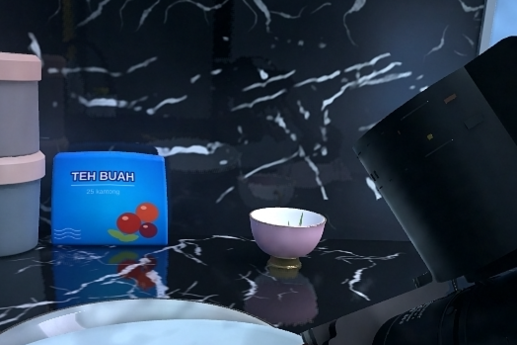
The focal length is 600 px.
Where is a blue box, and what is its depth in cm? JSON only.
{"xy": [104, 208], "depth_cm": 74.7}
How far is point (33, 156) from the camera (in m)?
0.694
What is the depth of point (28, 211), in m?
0.705
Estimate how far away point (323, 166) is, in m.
0.844
